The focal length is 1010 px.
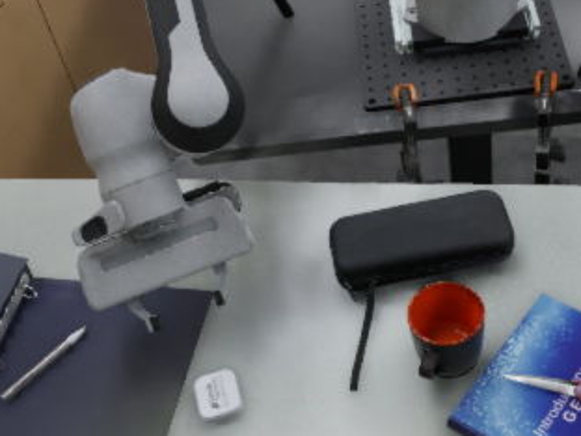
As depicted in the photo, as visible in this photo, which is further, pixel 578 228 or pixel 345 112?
pixel 345 112

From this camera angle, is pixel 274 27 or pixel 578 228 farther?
pixel 274 27

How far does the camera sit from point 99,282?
1.181 m

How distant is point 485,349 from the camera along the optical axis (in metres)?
1.193

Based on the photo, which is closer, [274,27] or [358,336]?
[358,336]

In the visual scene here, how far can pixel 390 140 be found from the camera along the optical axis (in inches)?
55.50

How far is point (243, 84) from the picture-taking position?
151.0 cm

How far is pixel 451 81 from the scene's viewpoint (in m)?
1.432

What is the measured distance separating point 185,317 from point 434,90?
0.475 metres

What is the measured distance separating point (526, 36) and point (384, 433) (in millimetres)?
640

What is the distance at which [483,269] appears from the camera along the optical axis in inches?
50.15

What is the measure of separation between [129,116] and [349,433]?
1.433 feet

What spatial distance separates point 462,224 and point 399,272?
101mm

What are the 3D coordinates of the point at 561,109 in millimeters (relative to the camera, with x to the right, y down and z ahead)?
(379, -152, 1376)

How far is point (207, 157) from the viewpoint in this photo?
1432 mm

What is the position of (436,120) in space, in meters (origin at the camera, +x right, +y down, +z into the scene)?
(0.205, -0.137, 1.398)

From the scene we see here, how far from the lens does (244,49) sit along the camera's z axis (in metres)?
1.566
